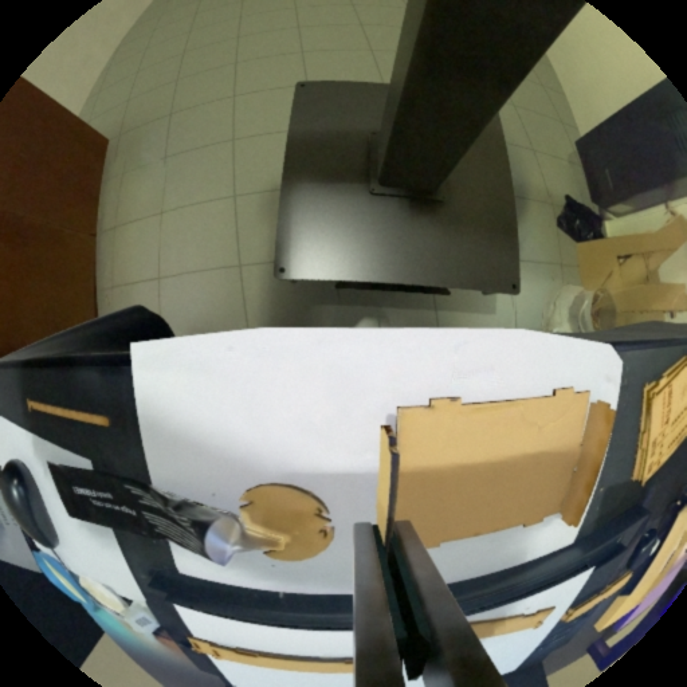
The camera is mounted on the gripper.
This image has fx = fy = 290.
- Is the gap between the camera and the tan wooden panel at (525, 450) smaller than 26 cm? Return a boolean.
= True
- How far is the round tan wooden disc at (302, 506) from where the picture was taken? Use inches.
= 5.0
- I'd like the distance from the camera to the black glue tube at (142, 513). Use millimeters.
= 125
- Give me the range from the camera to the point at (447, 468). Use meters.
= 0.125
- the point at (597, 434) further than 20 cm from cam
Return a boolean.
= False
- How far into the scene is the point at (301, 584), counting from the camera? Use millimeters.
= 134
